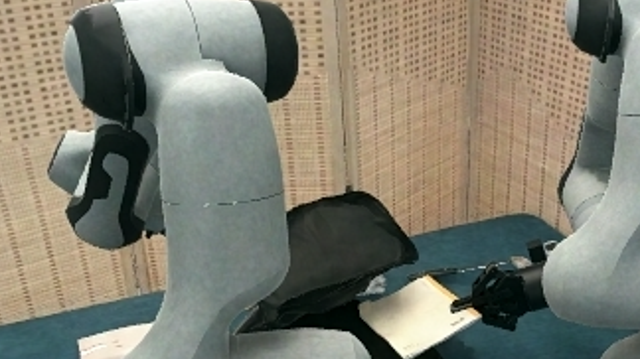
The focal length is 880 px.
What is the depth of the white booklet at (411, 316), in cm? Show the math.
Real size: about 14.7 cm
Endpoints: (379, 335), (453, 293)
Size in pixels = sqrt((453 - 379)^2 + (335 - 293)^2) = 85 px
Distance from the camera = focal length * real size / size in pixels = 880 * 14.7 / 85 = 152.2 cm
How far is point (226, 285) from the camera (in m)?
0.77
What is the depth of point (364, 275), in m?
1.49
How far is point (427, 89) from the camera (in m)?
2.05
